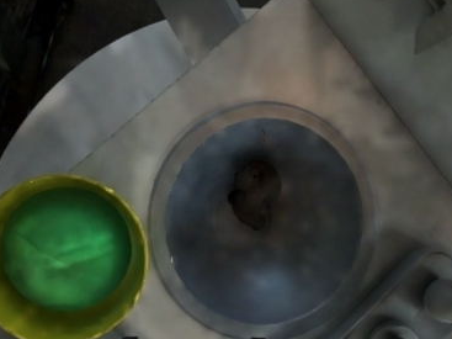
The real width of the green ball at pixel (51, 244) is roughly 2.4 inches.
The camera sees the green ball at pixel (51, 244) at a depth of 7.2 inches.
